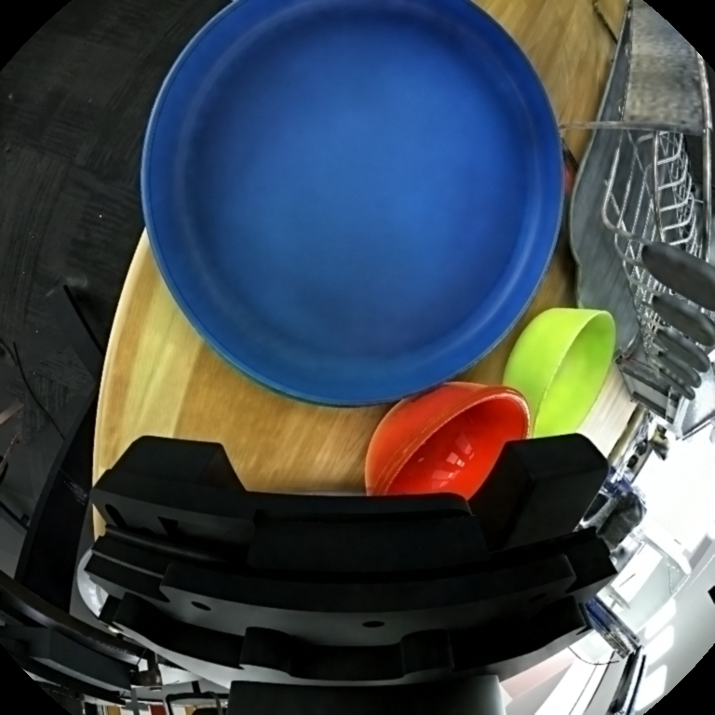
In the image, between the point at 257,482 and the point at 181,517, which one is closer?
the point at 181,517

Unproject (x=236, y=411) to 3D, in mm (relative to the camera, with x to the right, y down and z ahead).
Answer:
(-59, 26, 144)

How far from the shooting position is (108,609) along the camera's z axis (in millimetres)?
27

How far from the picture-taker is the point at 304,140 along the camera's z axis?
0.092 meters

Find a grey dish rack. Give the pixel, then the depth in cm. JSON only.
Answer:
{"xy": [668, 263], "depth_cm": 9.8}

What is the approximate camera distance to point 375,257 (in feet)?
0.412

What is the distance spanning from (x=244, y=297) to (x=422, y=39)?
133 millimetres

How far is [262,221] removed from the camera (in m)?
0.101

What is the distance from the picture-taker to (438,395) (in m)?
0.146

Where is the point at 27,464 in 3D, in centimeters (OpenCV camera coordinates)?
(-122.3, 39.5, 65.5)

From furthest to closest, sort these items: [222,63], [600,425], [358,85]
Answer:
[600,425]
[358,85]
[222,63]

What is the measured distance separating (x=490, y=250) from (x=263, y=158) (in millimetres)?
118

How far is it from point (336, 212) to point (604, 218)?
15.5 cm

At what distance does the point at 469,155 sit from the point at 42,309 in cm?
105.1

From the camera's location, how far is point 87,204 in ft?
1.769

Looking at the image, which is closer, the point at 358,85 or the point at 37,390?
the point at 358,85

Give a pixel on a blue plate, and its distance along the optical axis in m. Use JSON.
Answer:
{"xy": [397, 171], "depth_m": 0.110}

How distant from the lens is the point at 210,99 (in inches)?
2.80

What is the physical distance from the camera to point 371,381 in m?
0.146
